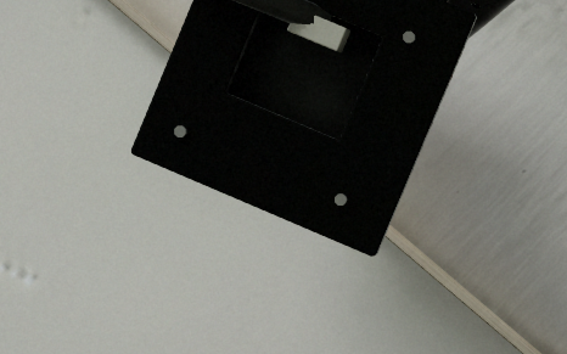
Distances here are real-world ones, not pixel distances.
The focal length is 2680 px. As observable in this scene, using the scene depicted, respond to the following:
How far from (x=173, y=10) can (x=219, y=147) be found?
0.481 ft

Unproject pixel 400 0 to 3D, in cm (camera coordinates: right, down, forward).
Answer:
(1.9, -2.8, 42.5)

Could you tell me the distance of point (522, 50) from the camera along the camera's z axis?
22.41 inches

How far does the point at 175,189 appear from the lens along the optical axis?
573 mm

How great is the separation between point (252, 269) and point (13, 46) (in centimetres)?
7.2

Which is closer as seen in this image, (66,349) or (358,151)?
(358,151)

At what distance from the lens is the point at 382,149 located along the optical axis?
0.426m

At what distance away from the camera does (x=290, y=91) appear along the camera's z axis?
17.06 inches

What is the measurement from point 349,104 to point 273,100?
0.041 ft

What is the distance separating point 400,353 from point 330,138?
0.144 meters

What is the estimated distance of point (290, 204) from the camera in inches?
16.84

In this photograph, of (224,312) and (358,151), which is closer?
(358,151)

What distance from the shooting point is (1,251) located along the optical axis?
1.868 ft

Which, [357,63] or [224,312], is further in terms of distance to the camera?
[224,312]

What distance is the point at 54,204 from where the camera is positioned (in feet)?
1.876

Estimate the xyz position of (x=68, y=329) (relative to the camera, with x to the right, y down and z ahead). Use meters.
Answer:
(-0.045, 0.032, 0.565)

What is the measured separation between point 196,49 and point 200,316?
14.5 cm

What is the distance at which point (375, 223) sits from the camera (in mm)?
426

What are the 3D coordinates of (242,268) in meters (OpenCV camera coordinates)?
(-0.009, 0.019, 0.568)

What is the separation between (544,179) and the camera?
56.2 centimetres
